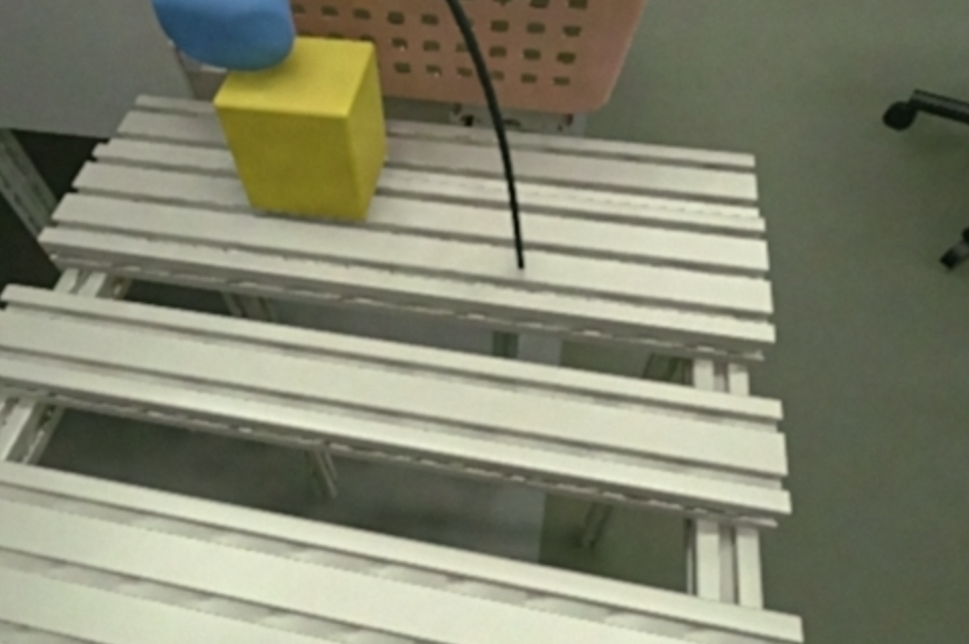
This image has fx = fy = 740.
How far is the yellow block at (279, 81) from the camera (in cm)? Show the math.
Physical size ≈ 9.2 cm
Edges: (217, 113), (358, 42)
Size in pixels = √((358 − 217)² + (113 − 42)²) = 158 px
Distance from the camera = focal length × physical size / size in pixels = 740 × 9.2 / 158 = 43.1 cm
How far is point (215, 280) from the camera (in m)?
0.468
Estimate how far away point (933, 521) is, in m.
1.065
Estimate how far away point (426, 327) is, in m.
1.317
